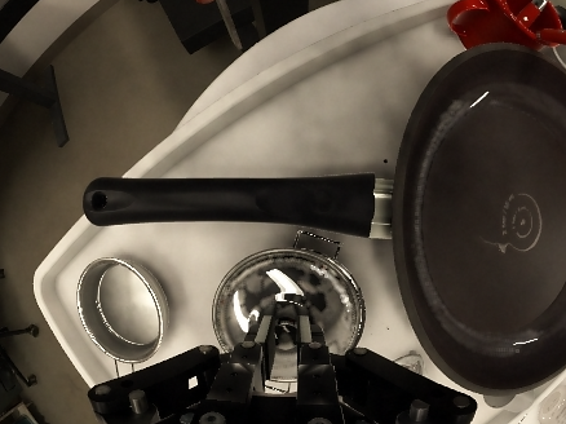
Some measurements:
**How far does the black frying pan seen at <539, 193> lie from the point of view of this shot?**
20.3 centimeters.

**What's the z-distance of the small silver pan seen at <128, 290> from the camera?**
23.3 centimeters.

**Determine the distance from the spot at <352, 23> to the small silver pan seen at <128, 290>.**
32.6 centimeters.

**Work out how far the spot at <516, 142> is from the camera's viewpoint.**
20.6 centimeters.

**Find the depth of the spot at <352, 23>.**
22.8 centimeters.

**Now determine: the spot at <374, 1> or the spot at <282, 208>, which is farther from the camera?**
The spot at <374, 1>.

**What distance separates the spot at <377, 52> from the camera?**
22.1 centimeters.

